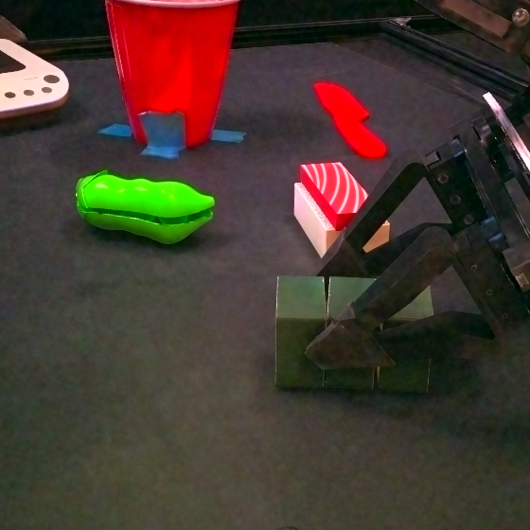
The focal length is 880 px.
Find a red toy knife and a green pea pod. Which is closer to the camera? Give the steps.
Red toy knife: pixel (344, 113), depth ≈ 73.5 cm
Green pea pod: pixel (154, 201), depth ≈ 49.1 cm
Comparison: 49.1 < 73.5
Closer: green pea pod
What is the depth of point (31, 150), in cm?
64.7
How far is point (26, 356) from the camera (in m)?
0.40
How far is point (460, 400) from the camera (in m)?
0.38
